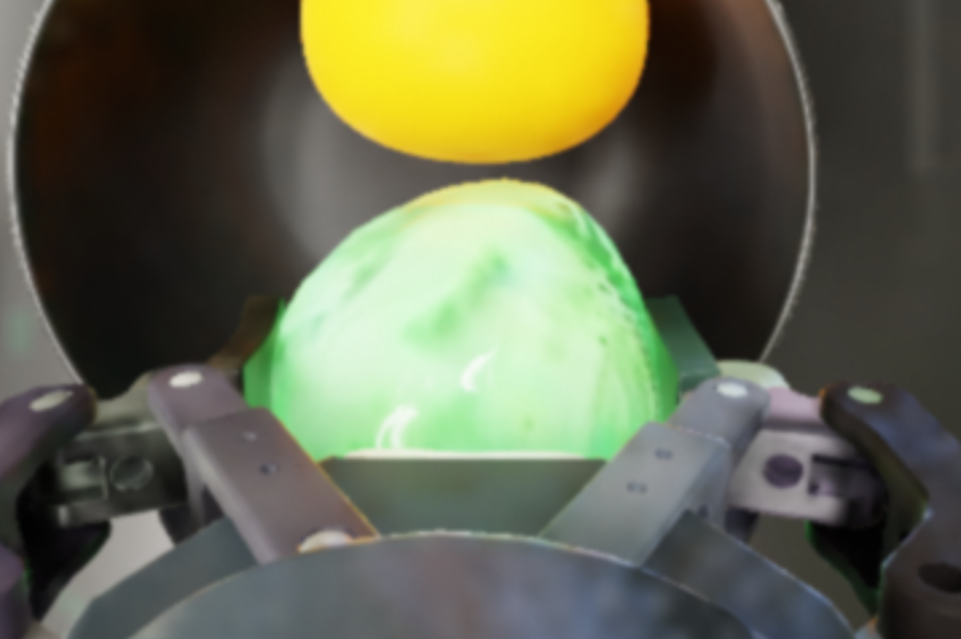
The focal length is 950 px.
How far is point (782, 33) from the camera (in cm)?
19.1
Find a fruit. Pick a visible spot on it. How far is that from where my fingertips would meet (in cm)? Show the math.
Where the fingertips would meet: pixel (464, 327), depth ≈ 20.6 cm
Fruit: pixel (471, 60), depth ≈ 17.9 cm
Forward = object depth - fingertip depth = 17.9 - 20.6 = -2.7 cm
Right of the fingertips ≈ 0.1 cm
Down from the fingertips ≈ -5.3 cm
Straight-line distance = sqrt(forward^2 + right^2 + down^2) = sqrt((-2.7)^2 + 0.1^2 + (-5.3)^2) = 5.9 cm
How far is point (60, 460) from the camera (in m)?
0.143
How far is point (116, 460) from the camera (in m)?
0.146
